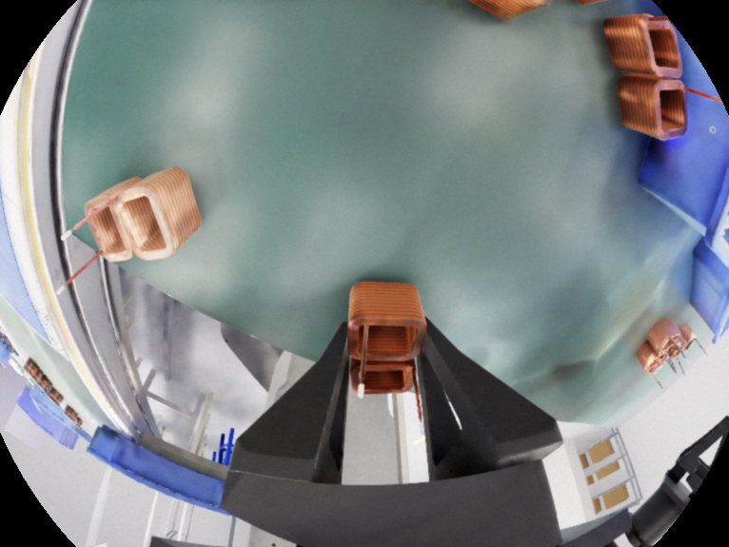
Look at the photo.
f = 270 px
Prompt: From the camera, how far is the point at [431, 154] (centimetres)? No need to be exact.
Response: 9

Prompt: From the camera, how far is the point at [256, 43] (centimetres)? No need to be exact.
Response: 6

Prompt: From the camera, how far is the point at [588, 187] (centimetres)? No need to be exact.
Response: 9

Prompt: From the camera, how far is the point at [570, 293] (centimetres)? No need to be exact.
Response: 12

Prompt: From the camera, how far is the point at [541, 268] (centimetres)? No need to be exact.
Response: 11

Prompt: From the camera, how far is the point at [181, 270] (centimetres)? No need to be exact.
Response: 12

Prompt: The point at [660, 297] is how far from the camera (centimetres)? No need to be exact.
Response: 13

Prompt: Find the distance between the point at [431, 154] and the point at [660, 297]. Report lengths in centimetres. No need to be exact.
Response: 23

